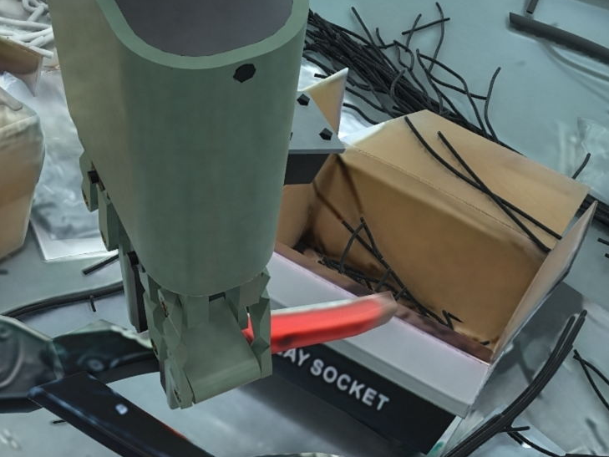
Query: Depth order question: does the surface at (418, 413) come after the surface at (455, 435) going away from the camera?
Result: No
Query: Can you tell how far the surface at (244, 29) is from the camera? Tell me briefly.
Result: The surface at (244, 29) sits about 212 millimeters away.
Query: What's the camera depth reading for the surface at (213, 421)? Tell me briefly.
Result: Roughly 543 millimeters from the viewpoint.
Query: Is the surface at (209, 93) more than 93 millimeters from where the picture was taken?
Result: Yes
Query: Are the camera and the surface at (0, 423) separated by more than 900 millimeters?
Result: No
